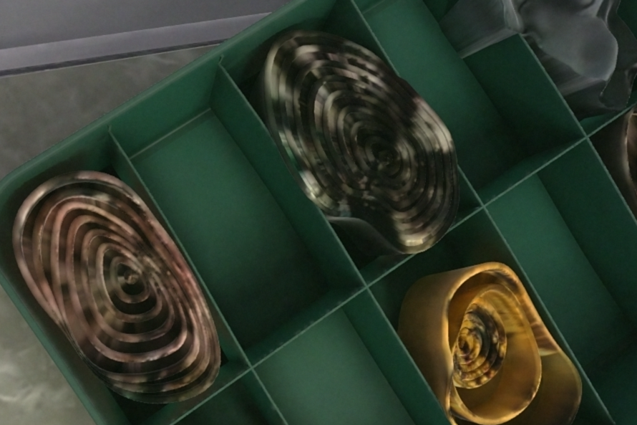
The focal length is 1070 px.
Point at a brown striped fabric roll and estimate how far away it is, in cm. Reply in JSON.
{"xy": [131, 323], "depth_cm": 44.4}
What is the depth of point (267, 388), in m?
0.501
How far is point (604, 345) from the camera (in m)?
0.535
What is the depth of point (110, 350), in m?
0.422
